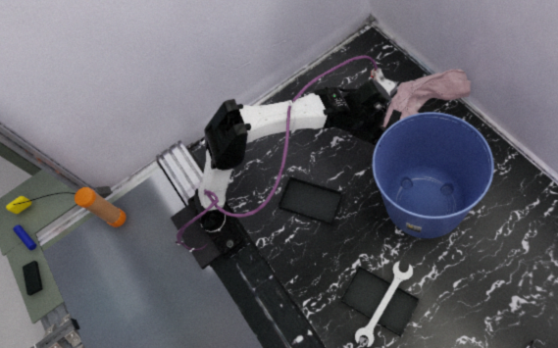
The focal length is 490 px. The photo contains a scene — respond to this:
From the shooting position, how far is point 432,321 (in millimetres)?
1149

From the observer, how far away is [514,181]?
124.1cm

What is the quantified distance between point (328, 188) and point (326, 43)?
0.53m

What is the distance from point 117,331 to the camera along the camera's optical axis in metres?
1.29

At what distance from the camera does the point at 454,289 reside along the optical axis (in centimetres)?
116.7

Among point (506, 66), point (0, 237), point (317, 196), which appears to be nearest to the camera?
point (506, 66)

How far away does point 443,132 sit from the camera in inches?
44.11

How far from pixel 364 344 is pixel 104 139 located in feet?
2.80

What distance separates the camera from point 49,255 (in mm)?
1427

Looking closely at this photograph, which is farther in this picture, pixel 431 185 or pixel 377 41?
pixel 377 41

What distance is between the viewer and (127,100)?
127.5 centimetres

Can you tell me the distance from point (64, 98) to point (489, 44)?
3.342 ft

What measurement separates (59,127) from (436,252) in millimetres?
986

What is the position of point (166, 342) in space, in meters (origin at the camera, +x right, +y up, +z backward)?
(-0.285, -0.426, -1.256)

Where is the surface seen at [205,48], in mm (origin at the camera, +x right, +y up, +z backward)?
(-197, 338, -1298)

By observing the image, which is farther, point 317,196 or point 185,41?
point 317,196

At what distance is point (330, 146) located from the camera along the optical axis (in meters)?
1.39
